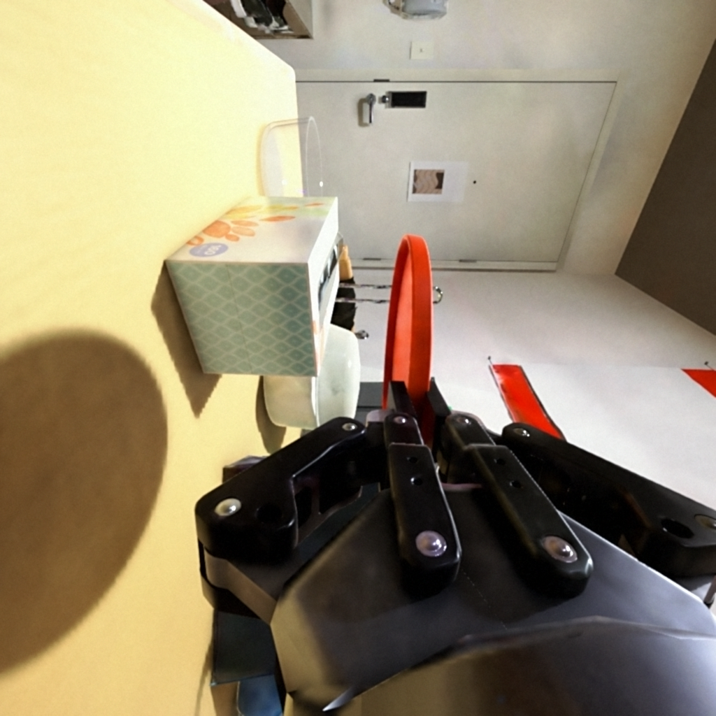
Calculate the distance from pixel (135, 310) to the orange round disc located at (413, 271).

My estimate is 21 cm.

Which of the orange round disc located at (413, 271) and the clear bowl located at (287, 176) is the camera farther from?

The clear bowl, I'd say.

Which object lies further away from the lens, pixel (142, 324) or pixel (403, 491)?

Pixel (142, 324), it's more distant.

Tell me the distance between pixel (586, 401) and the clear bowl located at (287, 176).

Roughly 123 cm.

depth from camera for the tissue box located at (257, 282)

Depth: 29 cm.

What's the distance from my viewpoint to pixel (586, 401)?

Approximately 121 cm.

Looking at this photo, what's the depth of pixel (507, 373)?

Estimated at 136 cm.

